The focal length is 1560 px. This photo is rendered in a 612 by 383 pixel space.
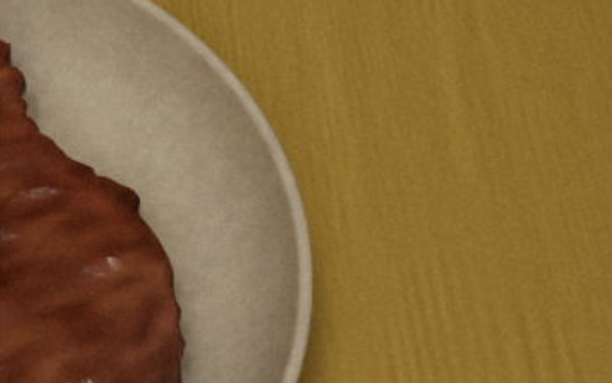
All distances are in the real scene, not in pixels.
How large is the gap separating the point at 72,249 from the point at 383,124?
10.7cm

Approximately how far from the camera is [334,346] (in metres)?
0.39

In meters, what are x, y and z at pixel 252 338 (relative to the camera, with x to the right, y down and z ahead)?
(-0.013, 0.034, 0.364)

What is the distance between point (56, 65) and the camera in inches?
16.27

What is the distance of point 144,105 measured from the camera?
40.6cm

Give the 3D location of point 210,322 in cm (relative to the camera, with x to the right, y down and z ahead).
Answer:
(-2.3, 3.1, 37.3)

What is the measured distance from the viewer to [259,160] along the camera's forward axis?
14.98 inches

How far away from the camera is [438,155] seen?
1.405 ft

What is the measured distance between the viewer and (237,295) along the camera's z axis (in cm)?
37.5

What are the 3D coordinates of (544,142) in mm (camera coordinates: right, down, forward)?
(66, -13, 437)

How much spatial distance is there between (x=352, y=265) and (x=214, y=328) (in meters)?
0.05

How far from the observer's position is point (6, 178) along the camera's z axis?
375mm

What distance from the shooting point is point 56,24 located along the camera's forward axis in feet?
1.35

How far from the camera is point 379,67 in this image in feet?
1.46

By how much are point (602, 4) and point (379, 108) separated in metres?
0.09
